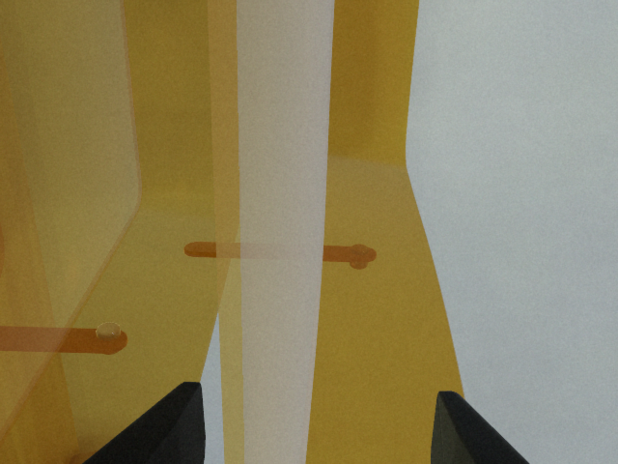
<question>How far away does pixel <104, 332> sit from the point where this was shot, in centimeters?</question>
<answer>Roughly 24.5 centimeters.</answer>
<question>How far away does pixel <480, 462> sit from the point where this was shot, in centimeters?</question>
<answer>Roughly 8.2 centimeters.</answer>
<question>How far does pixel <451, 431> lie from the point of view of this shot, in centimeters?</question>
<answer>Roughly 9.6 centimeters.</answer>
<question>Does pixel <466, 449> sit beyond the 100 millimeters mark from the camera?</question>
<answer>No.</answer>
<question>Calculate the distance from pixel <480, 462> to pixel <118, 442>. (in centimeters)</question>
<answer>Roughly 4.4 centimeters.</answer>
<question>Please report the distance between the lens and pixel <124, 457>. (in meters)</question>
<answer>Roughly 0.081 meters.</answer>
